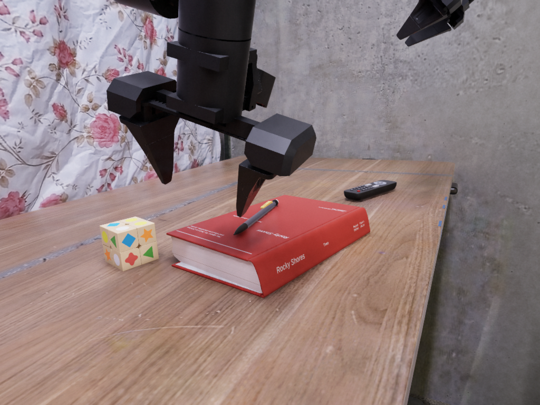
Depth to the puzzle cube @ column 129, row 233, please.
That's 0.454 metres.
What's the distance from my viewpoint to the black tv remote @ column 371, row 187?
Roughly 0.746 metres.
Tell me the distance from the viewpoint to the red book @ column 251, row 254.
Approximately 0.394 metres.
Which is at a greater distance from the camera, pixel column 332, row 130 or the mechanical pencil @ column 275, row 202?
Pixel column 332, row 130 is further away.
Distance of pixel column 383, row 104 from camera < 0.63 metres? True or false?
false
